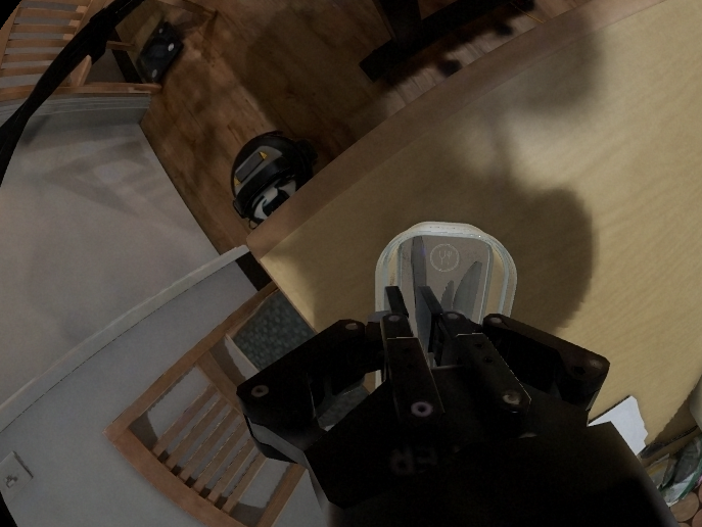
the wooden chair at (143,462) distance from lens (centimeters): 46
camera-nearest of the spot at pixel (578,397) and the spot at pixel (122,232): spot at pixel (578,397)
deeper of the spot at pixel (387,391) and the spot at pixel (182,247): spot at pixel (182,247)
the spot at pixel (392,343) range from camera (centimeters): 10
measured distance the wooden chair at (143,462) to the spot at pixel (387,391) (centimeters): 74
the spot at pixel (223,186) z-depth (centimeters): 112
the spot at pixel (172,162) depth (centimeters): 116
